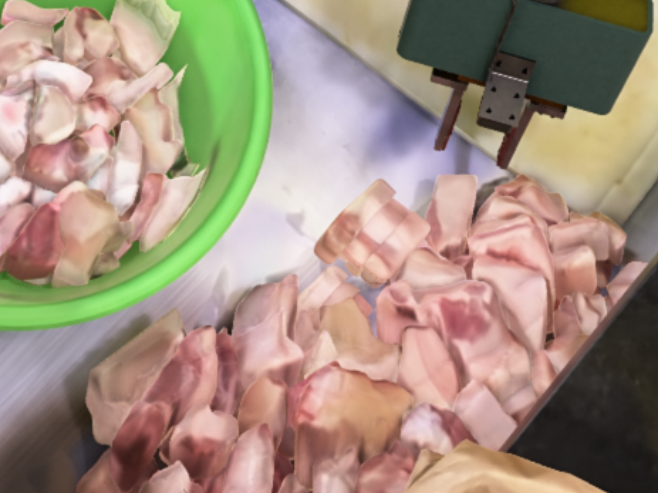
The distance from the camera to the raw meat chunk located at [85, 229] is 1000 millimetres.
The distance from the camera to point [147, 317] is 1072 millimetres.
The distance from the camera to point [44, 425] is 1044 millimetres.
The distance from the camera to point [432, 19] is 947 millimetres.
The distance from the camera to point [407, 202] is 1119 millimetres.
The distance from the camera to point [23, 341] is 1057 millimetres.
